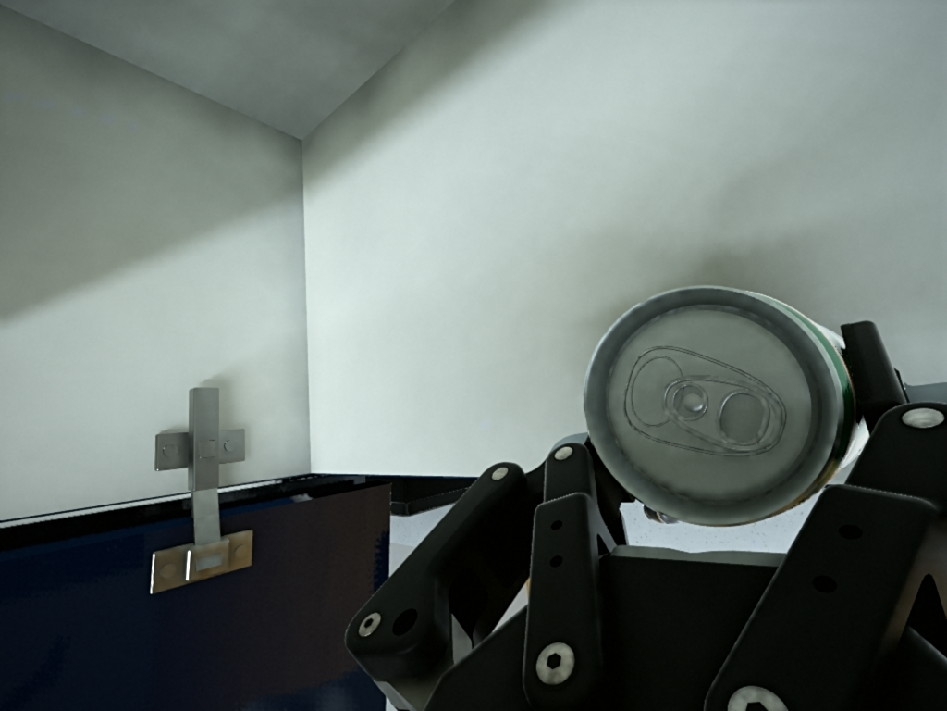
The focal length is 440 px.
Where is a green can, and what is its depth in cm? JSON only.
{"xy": [727, 414], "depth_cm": 9.3}
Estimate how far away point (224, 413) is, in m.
0.34
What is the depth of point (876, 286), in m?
0.15
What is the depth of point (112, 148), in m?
0.32
